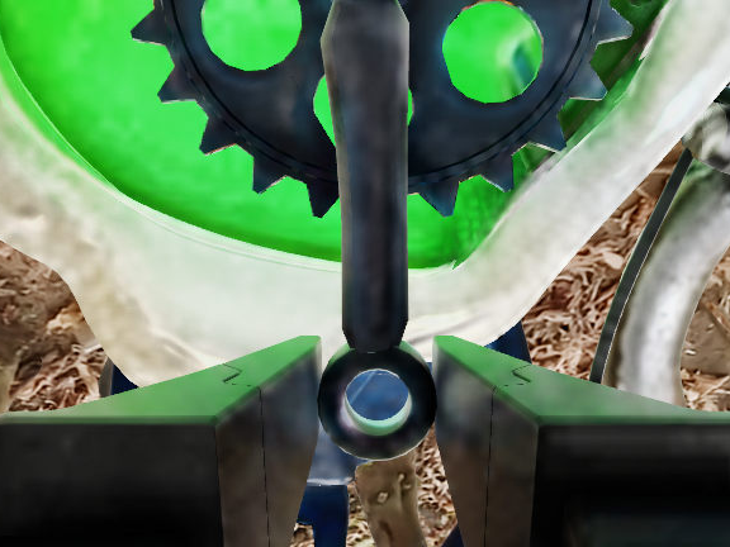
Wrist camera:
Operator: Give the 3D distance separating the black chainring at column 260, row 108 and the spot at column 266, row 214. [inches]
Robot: 3.0 inches.
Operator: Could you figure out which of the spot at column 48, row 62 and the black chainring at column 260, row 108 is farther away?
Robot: The spot at column 48, row 62.
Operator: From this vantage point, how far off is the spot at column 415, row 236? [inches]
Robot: 10.4 inches.
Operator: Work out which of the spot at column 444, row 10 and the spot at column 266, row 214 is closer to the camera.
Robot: The spot at column 444, row 10.
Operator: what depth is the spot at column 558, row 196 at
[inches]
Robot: 9.0 inches.
